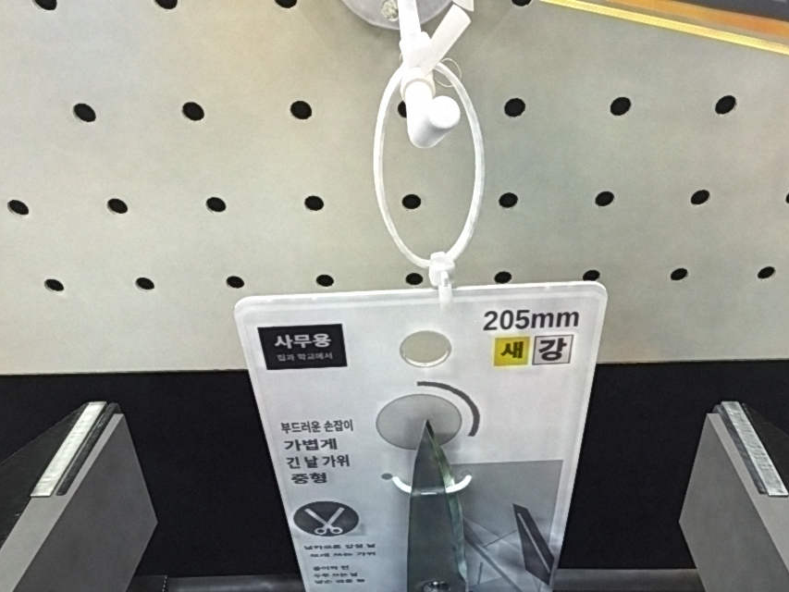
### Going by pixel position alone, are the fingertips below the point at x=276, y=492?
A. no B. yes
A

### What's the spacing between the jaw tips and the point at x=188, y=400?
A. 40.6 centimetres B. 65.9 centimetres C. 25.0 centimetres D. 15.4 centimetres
C

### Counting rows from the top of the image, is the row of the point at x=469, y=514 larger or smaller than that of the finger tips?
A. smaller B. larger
B

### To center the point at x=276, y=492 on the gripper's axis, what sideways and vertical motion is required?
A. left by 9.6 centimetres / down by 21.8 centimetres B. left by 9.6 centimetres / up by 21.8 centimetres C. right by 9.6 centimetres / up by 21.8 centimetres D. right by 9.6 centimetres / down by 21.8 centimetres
A

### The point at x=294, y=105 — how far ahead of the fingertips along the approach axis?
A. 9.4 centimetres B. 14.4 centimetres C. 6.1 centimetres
B

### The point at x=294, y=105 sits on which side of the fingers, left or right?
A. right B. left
B

